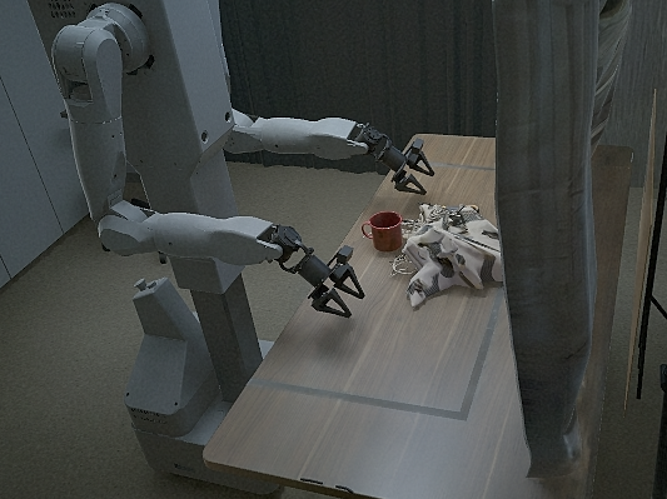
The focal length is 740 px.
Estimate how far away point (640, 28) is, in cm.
338.9
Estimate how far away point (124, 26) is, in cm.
166.4
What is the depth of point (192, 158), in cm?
187.5
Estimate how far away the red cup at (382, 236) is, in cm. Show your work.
True size ≈ 11.2 cm
Edge pixels: (382, 211), (382, 251)
Apparent size = 251 - 211 = 40 px
Distance from the camera = focal length × true size / apparent size = 740 × 11.2 / 40 = 207.2 cm
